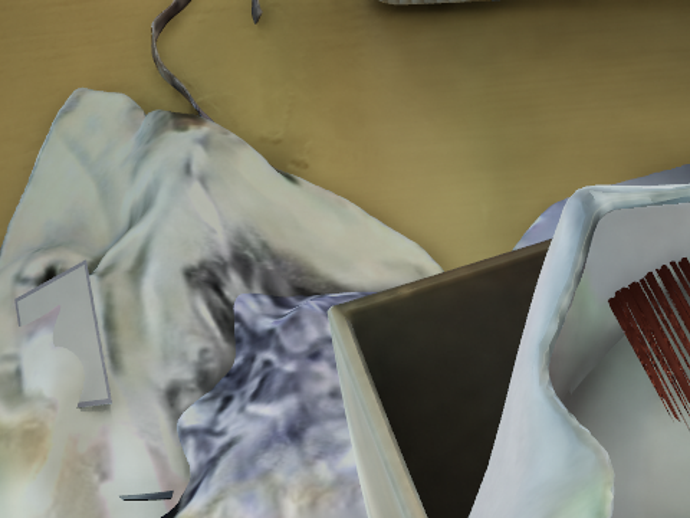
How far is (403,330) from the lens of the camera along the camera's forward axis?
4.460ft

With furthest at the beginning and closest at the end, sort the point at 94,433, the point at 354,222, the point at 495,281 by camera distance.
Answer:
the point at 354,222, the point at 94,433, the point at 495,281

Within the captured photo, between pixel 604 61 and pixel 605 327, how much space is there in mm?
475

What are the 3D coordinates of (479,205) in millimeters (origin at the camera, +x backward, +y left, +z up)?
(-1732, -63, 25)

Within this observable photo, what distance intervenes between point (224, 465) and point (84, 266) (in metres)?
0.15

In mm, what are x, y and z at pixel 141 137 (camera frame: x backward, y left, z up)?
(-1763, 98, 58)

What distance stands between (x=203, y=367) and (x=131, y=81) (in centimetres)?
22.2

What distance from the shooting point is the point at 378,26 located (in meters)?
1.82

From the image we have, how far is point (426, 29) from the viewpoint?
181.5 centimetres

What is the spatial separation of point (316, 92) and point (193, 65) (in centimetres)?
6.7

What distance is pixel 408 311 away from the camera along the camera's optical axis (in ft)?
4.44

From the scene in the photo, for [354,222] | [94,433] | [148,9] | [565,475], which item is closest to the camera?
[565,475]

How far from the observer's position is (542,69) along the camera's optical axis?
178.6 centimetres

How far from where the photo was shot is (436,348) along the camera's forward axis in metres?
1.37

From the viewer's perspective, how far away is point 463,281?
134.9 cm

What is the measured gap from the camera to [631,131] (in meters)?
1.75

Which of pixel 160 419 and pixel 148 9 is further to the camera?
pixel 148 9

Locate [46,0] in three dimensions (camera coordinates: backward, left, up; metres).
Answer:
(-1.863, 0.151, 0.131)

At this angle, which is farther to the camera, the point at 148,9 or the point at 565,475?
the point at 148,9

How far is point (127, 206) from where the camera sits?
1.73 meters

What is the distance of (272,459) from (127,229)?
0.19m

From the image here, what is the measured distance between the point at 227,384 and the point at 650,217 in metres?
0.40

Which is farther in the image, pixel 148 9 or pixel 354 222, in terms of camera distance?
pixel 148 9
